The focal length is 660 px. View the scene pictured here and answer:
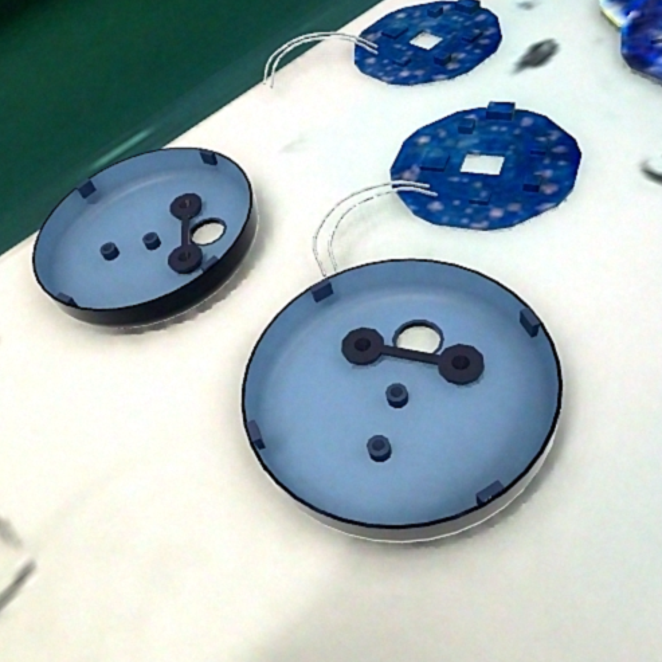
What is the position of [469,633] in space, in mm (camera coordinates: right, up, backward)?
(24, -52, -116)

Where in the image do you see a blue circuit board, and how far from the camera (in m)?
(419, 184), 0.183 m

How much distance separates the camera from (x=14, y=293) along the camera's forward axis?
7.59 inches

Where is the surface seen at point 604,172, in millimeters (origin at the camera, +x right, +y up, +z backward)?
(73, 42, -178)

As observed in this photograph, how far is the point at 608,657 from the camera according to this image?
11.1 centimetres

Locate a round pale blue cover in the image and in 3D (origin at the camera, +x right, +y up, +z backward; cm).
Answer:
[322,434], at (-0.2, -2.2, -14.3)

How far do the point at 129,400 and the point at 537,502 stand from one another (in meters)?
0.10

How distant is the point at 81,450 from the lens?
0.15 meters

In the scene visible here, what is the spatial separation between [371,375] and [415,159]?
76 millimetres

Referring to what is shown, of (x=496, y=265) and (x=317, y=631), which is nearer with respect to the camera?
(x=317, y=631)

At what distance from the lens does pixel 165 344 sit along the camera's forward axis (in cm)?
16.9

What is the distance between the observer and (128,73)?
283 mm

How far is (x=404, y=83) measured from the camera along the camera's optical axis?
0.22 m

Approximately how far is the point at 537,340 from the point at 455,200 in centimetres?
5.4

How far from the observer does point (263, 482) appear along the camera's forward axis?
5.53 inches

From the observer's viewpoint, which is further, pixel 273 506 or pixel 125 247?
pixel 125 247

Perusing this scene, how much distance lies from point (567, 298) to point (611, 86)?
0.08m

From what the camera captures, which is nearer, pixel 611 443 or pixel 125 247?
pixel 611 443

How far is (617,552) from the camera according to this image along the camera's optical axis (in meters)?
0.12
